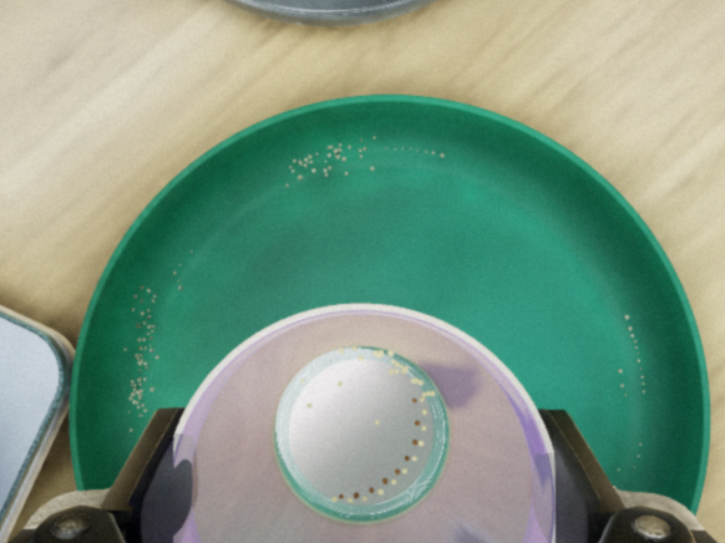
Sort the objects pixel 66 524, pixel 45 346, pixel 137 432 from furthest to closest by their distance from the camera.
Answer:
pixel 137 432 > pixel 45 346 > pixel 66 524

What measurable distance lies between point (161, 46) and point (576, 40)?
0.14 m

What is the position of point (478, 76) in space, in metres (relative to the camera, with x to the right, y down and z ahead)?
(0.038, -0.064, 0.226)

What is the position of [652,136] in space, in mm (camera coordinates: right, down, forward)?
(94, -44, 225)

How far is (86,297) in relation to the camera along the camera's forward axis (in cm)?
22.3

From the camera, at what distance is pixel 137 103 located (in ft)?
0.74

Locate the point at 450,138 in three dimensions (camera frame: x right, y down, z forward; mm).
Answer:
(28, -42, 217)

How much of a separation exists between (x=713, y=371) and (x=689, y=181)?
2.43 inches

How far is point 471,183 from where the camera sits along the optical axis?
8.72 inches

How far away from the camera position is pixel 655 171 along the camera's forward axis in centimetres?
22.4

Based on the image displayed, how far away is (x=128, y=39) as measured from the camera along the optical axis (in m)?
0.23

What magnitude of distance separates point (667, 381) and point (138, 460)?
0.526ft

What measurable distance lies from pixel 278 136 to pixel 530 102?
0.272 ft

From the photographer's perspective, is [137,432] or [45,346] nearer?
[45,346]

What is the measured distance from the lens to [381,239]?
221 mm

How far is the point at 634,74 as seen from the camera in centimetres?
22.6

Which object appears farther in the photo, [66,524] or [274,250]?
[274,250]

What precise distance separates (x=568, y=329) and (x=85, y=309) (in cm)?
15.5

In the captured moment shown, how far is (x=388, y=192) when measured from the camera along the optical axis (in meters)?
0.22

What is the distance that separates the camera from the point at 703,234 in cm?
22.3

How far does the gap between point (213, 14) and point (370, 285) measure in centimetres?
10.3

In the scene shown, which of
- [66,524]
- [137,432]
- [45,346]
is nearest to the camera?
[66,524]

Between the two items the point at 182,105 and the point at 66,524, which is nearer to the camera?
the point at 66,524
